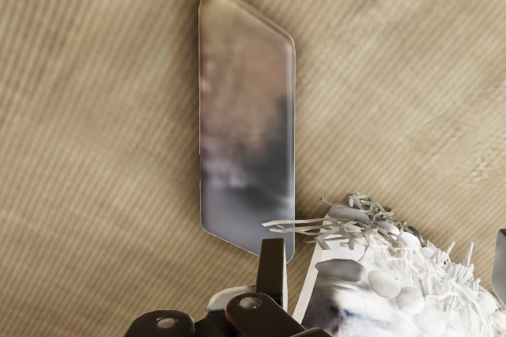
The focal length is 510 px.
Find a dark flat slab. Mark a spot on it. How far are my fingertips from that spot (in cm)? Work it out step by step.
Where the fingertips would meet: pixel (386, 251), depth ~ 17.3 cm
Dark flat slab: pixel (260, 77), depth ~ 22.8 cm
Ahead = object depth - fingertip depth = 22.8 - 17.3 = 5.5 cm
Right of the fingertips ~ -4.8 cm
Down from the fingertips ~ -7.5 cm
Straight-line distance = sqrt(ahead**2 + right**2 + down**2) = sqrt(5.5**2 + (-4.8)**2 + (-7.5)**2) = 10.5 cm
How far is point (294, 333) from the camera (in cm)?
10.7
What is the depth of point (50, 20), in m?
0.222
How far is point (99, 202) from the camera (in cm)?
27.8
